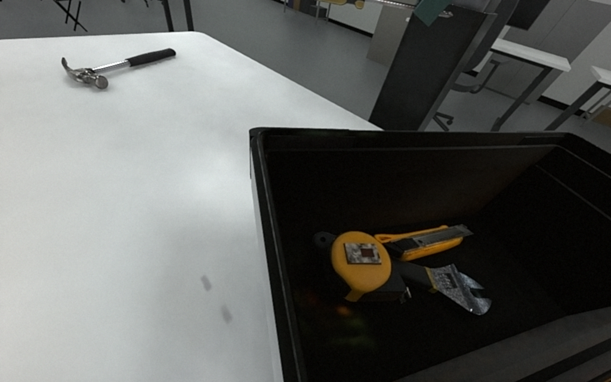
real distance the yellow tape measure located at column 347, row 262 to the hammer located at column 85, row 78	22.1 inches
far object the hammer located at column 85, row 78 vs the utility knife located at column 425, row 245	The hammer
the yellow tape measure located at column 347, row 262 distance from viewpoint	7.9 inches
